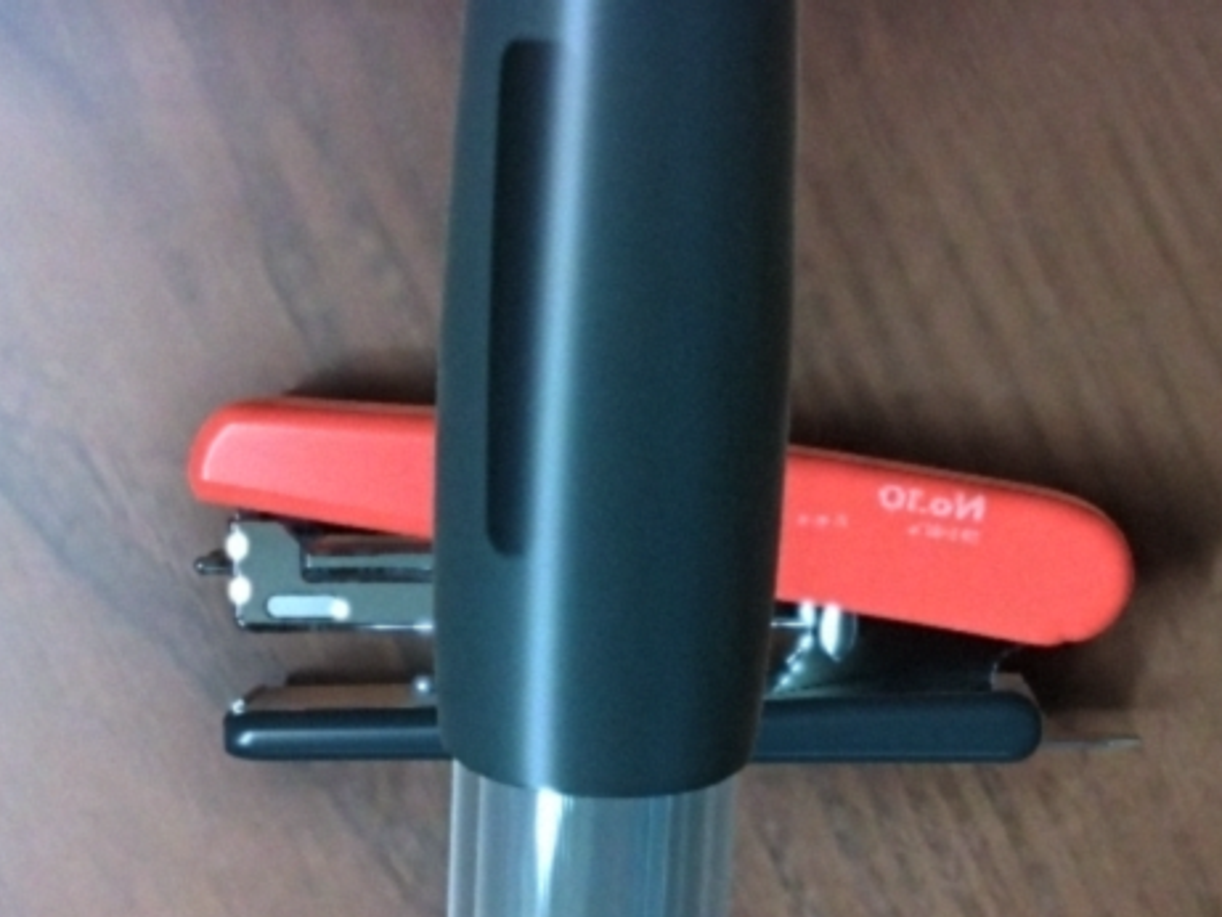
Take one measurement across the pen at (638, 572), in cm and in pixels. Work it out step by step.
Real size ≈ 1.1 cm
Edge pixels: (432, 565), (776, 577)
Size in pixels = √((776 − 432)² + (577 − 565)²) = 344 px
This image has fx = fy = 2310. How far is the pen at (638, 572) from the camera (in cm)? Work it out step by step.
Depth = focal length × real size ÷ size in pixels = 2310 × 1.1 ÷ 344 = 7.4 cm
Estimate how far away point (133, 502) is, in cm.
27.5
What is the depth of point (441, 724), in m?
0.079
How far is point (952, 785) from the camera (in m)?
0.272
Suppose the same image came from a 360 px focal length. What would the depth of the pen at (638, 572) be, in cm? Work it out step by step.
Depth = focal length × real size ÷ size in pixels = 360 × 1.1 ÷ 344 = 1.2 cm
